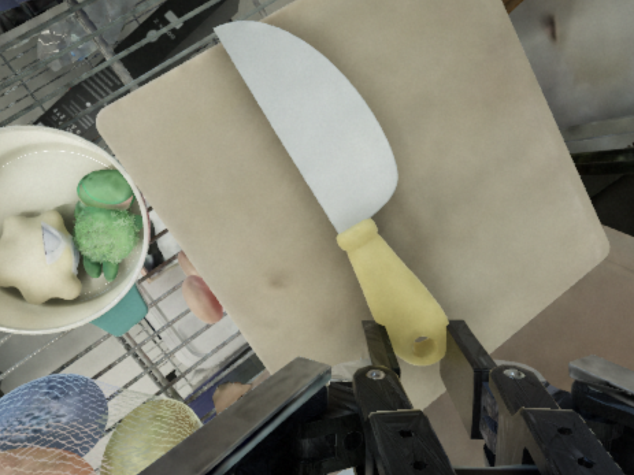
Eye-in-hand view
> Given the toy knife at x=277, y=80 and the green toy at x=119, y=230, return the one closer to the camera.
the toy knife
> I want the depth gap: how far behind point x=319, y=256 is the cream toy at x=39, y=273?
145 millimeters
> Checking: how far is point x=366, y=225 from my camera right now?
148 millimeters
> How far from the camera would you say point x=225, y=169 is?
153 millimeters
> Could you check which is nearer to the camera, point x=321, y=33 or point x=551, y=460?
point x=551, y=460
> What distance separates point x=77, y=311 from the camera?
320 millimeters
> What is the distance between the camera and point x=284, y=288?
161 millimeters
